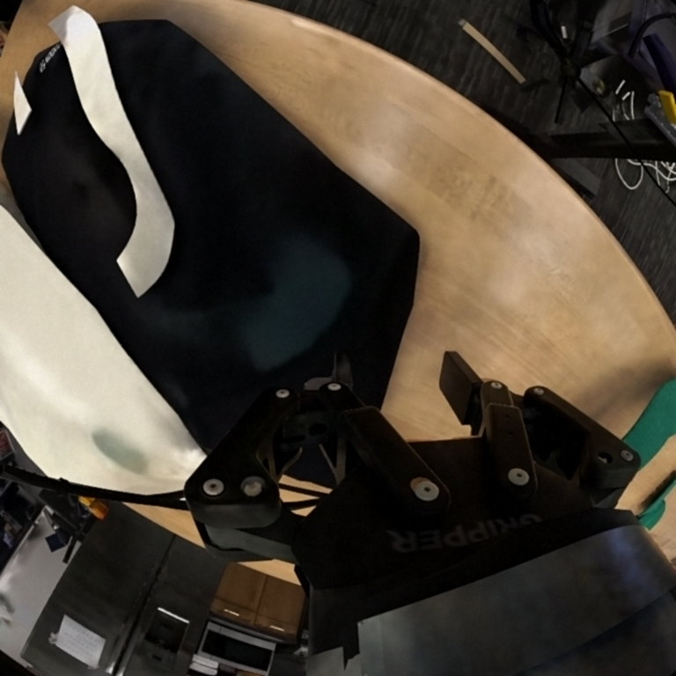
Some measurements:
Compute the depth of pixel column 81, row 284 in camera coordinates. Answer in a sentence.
In camera coordinates, pixel column 81, row 284 has a depth of 182 mm.

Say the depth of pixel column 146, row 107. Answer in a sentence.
Pixel column 146, row 107 has a depth from the camera of 121 mm.

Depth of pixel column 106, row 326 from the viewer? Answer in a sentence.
In this image, the depth of pixel column 106, row 326 is roughly 196 mm.

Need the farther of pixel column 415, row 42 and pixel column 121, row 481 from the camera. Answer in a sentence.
Of pixel column 415, row 42 and pixel column 121, row 481, the one farther from the camera is pixel column 415, row 42.

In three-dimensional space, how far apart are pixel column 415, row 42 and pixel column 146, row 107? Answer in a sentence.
A string stretched from pixel column 415, row 42 to pixel column 146, row 107 would measure 1174 mm.

